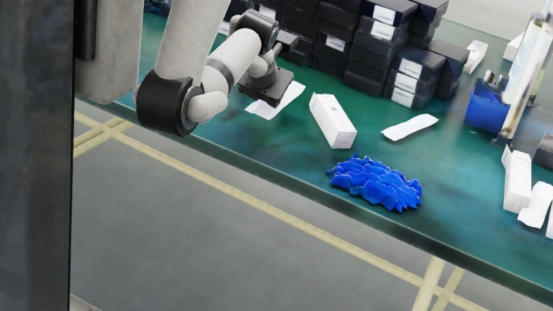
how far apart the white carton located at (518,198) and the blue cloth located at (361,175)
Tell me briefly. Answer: The distance is about 1.0 ft.
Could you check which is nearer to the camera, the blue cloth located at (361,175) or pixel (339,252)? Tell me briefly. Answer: The blue cloth located at (361,175) is closest.
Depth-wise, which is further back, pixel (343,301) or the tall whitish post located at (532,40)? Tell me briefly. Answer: Looks like pixel (343,301).
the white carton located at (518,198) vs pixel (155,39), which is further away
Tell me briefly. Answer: That would be pixel (155,39).
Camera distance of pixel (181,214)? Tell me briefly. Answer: 7.9 ft from the camera.
